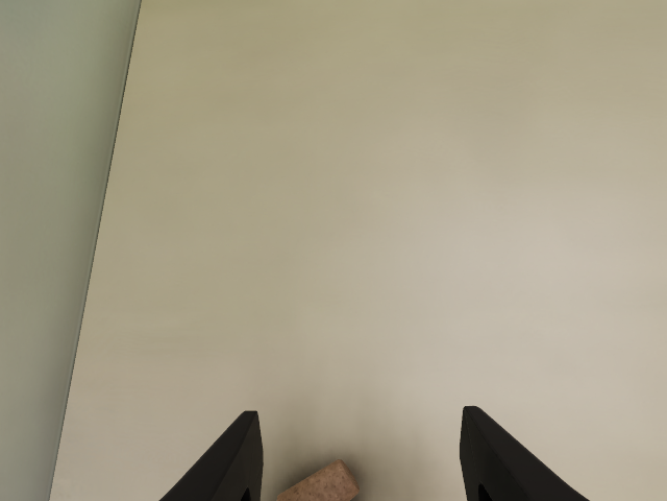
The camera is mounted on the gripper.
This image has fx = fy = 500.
Left or right of the claw is pixel (x=449, y=360)?
Right.
Check the wrist cam and decide if the hand goes up or down to aim at pixel (x=310, y=454).
Down.
How far is pixel (x=310, y=454) displaced sideways from the gripper fingers?
1.8cm to the left.
Which direction and how far sideways to align the fingertips with pixel (x=541, y=237)?
9.4cm to the right.
how far do I still have to push forward to be even with pixel (x=541, y=237)
14.4cm.
